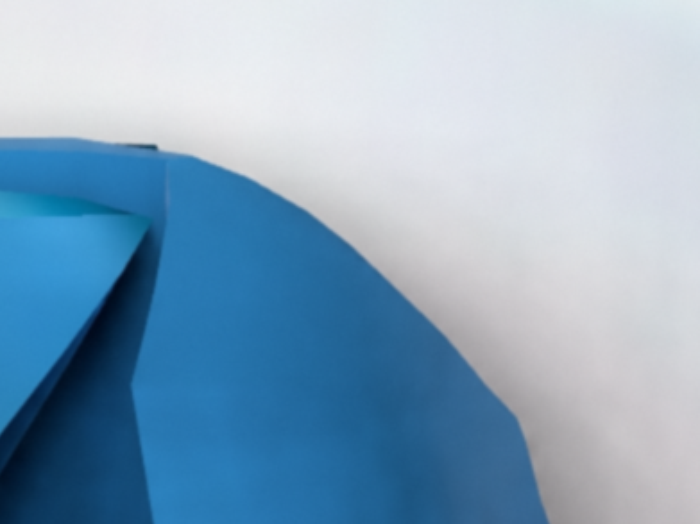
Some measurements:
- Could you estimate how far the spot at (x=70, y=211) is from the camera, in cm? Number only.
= 10.3
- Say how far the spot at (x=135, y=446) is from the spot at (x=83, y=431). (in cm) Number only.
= 0.4
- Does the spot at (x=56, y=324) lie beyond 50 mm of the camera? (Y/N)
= Y
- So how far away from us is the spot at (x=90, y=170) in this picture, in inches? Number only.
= 4.1
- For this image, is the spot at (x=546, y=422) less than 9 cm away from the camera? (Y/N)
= N
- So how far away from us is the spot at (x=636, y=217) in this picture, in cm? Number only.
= 13.4
